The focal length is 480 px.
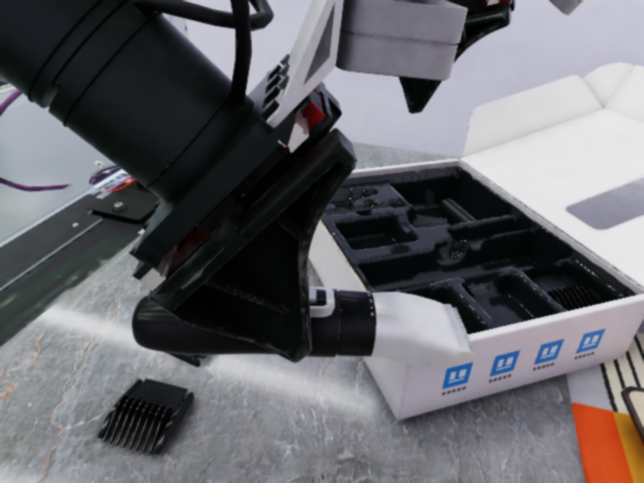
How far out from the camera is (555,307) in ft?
1.17

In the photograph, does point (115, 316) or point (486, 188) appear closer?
point (115, 316)

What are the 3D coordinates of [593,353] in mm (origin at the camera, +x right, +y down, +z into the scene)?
(208, 86, 366)

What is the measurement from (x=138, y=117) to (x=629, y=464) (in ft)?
1.15

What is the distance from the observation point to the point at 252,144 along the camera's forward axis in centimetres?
16.6

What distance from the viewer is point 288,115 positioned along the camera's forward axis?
0.16 meters

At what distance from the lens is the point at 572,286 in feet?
1.27

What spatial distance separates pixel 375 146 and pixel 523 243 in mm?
358

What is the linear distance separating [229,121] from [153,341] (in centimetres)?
12.5

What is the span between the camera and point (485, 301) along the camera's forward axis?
0.39 meters

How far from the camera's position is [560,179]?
1.601 ft

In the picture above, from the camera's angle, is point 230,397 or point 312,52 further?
point 230,397

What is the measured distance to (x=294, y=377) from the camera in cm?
36.1

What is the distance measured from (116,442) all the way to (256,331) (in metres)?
0.16

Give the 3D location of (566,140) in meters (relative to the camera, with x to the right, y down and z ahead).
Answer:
(0.280, -0.116, 0.548)

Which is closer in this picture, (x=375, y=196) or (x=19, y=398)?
(x=19, y=398)

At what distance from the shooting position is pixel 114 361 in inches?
14.51
